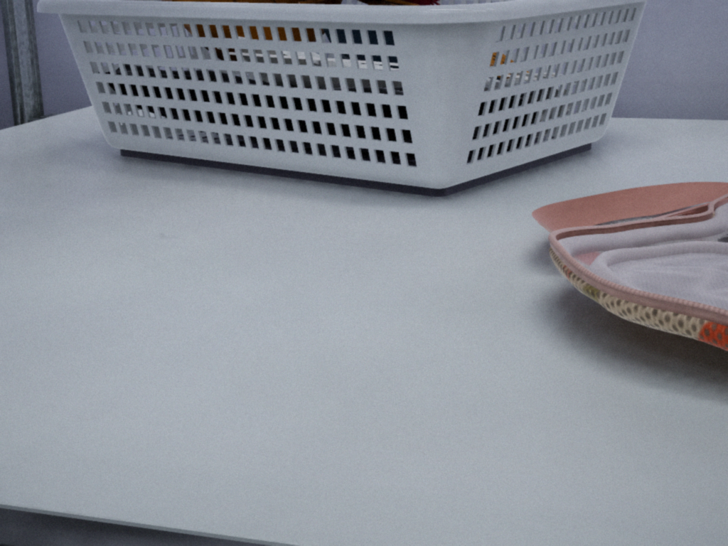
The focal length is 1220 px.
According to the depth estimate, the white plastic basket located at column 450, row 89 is 631 millimetres from the camera.
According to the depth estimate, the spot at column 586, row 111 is 758 millimetres from the camera.
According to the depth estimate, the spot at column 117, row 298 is 497 millimetres from the camera.
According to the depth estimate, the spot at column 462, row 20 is 600 millimetres from the camera.
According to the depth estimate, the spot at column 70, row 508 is 315 millimetres from the camera.
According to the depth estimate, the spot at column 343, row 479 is 328 millimetres from the camera.
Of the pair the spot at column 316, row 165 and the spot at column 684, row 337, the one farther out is the spot at column 316, row 165.
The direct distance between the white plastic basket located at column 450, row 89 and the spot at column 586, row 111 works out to 157 millimetres.
